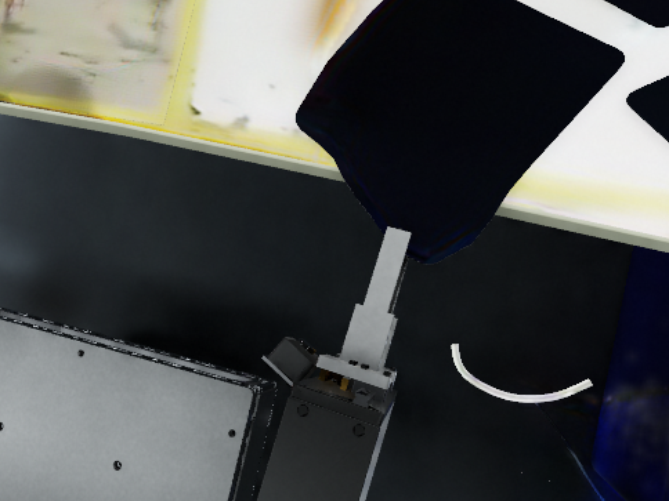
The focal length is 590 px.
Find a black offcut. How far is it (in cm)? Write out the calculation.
Position in the image: (459, 77)
Edges: (358, 201), (525, 4)
Size in the image = √((525 - 358)² + (201 - 4)²) = 258 px
True size ≈ 15.1 cm
Depth = focal length × true size / size in the image = 590 × 15.1 / 258 = 34.5 cm
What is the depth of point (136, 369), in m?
0.783
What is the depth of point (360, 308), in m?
0.319
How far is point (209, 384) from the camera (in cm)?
75.8
